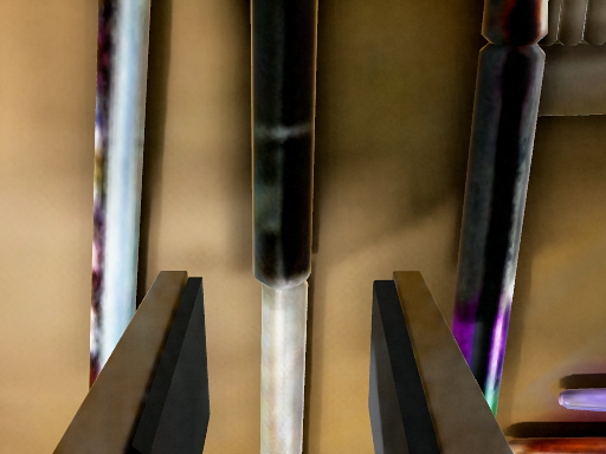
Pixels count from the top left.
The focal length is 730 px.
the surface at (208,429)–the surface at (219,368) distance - 15 millimeters
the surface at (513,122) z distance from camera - 115 millimeters
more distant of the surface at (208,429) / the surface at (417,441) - the surface at (208,429)
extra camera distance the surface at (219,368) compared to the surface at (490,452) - 80 millimeters
